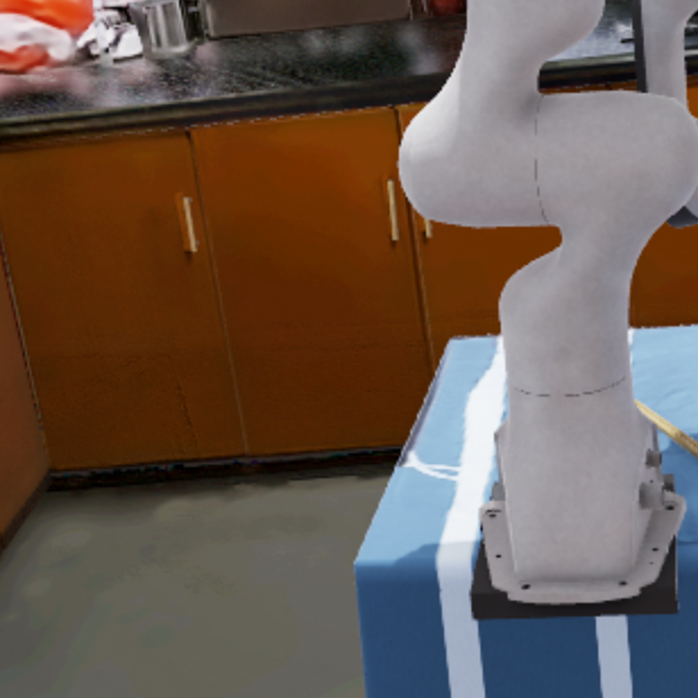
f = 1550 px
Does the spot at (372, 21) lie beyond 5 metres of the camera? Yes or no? No
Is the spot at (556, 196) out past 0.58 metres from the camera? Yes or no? Yes
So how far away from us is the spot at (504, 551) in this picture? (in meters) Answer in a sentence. I'd say 1.34 metres.
